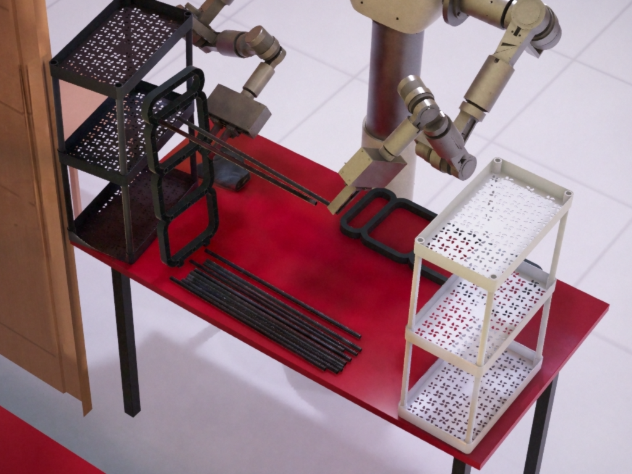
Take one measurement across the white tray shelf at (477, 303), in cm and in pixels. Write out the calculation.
Actual size ≈ 68.7 cm
Edges: (451, 445), (505, 159)
Size in pixels = sqrt((505 - 451)^2 + (445 - 159)^2) = 291 px
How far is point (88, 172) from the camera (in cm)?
405.0
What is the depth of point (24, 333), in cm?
479.6
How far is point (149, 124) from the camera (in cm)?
387.2
